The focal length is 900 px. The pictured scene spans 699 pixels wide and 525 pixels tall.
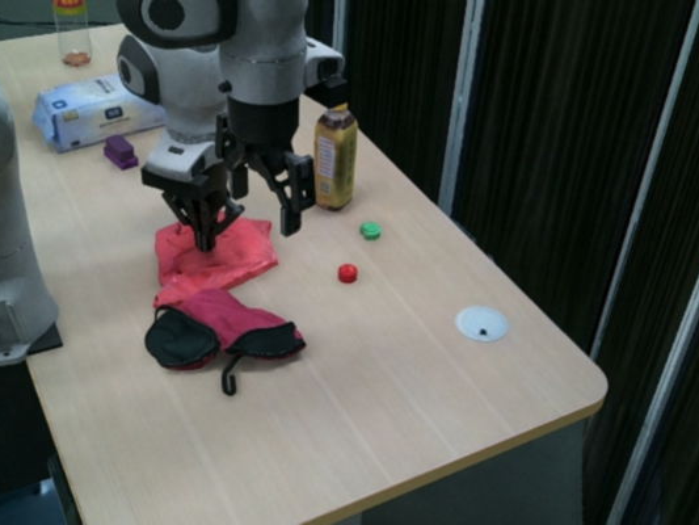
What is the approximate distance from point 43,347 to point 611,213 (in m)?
1.057

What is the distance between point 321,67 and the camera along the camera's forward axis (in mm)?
930

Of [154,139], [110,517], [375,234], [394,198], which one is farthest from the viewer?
[154,139]

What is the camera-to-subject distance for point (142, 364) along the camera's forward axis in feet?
3.953

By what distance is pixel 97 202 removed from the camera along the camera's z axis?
149.0 centimetres

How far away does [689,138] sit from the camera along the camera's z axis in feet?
4.154

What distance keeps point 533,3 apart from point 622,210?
43.0 cm

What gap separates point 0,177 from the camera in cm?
105.1

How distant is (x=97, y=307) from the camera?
1.288 m

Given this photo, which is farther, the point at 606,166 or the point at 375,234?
the point at 606,166

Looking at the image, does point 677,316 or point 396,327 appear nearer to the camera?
point 677,316

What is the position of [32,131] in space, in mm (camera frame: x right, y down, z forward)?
(-575, -237, 1654)

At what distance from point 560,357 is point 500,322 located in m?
0.102

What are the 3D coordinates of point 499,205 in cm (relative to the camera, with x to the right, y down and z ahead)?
(33.2, -12.7, 199.9)

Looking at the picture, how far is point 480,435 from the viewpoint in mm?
1136

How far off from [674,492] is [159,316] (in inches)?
28.99

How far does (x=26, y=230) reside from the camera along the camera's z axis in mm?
1167
